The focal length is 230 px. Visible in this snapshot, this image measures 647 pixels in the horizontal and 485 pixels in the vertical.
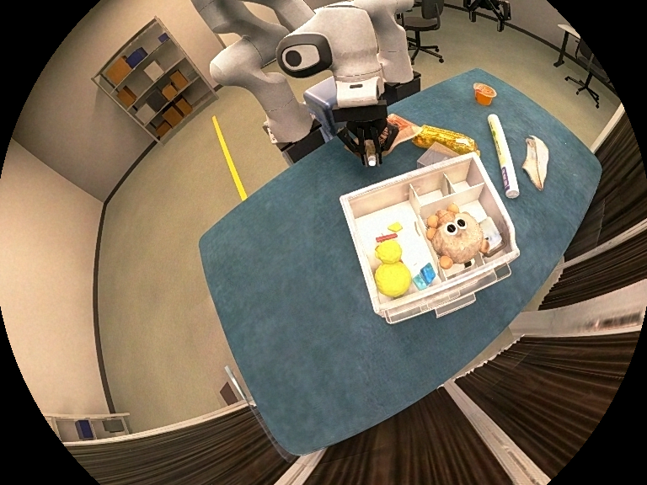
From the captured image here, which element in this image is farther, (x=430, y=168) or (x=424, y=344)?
(x=424, y=344)

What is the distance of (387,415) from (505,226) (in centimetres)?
41.8

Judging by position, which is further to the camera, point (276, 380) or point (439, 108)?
point (439, 108)

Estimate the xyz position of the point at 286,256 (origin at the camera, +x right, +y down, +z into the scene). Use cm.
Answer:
(-9.5, 3.5, 57.2)

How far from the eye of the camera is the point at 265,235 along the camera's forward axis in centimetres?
61.6

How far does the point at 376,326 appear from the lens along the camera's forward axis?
447 mm

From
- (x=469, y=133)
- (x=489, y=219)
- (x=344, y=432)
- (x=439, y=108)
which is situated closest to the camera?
(x=489, y=219)

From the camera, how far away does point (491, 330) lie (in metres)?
0.36

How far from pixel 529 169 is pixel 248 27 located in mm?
855

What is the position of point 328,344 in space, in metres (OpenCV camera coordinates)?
(0.012, 0.223, 0.461)

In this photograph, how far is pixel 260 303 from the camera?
544mm

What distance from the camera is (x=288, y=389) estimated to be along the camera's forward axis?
1.456 ft

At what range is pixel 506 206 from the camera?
44.1 centimetres

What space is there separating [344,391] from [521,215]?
0.60 meters

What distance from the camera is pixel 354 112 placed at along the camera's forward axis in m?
0.33

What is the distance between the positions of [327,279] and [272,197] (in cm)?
30.7

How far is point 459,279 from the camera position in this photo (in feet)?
0.79
